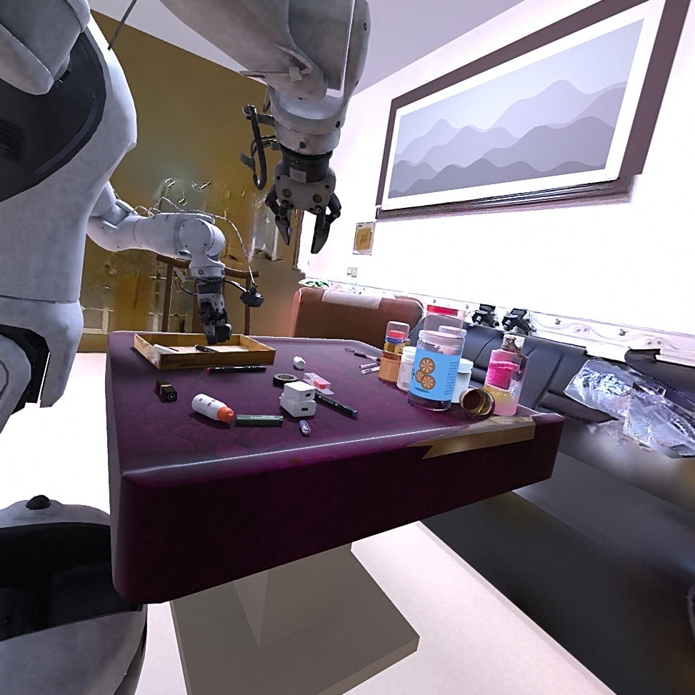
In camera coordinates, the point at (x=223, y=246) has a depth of 946mm.
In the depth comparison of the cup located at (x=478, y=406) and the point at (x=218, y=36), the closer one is the point at (x=218, y=36).
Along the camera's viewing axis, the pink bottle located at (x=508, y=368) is 874mm out.
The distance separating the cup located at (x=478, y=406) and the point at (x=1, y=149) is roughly 955mm.
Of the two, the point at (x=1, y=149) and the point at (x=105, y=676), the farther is the point at (x=105, y=676).
